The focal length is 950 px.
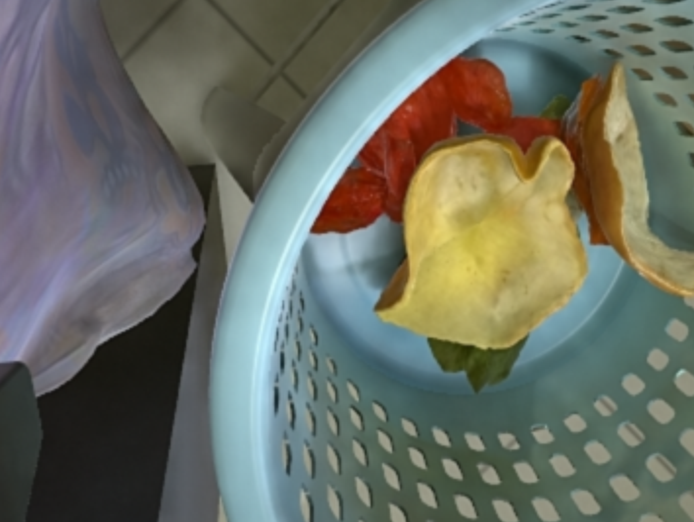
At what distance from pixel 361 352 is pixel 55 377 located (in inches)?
9.28

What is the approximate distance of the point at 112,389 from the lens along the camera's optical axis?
459 mm

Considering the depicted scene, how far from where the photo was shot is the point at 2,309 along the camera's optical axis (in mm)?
235

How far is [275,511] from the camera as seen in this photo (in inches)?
10.95

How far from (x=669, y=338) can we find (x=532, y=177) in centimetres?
15.2

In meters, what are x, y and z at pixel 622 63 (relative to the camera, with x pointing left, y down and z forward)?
(-0.133, -0.095, 0.457)

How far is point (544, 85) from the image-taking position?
1.688 ft

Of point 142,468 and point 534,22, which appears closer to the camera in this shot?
point 142,468

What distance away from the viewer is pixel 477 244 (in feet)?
1.54

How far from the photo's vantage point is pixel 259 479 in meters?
0.27

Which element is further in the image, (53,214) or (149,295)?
(149,295)

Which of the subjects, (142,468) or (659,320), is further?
(659,320)

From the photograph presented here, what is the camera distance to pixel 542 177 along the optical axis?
44.1 cm

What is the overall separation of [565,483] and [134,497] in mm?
211

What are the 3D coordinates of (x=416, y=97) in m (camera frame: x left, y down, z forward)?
(-0.033, -0.078, 0.452)

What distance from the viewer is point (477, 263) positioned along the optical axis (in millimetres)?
473

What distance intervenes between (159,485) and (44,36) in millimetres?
190

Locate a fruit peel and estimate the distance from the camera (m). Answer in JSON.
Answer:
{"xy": [500, 214], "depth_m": 0.460}
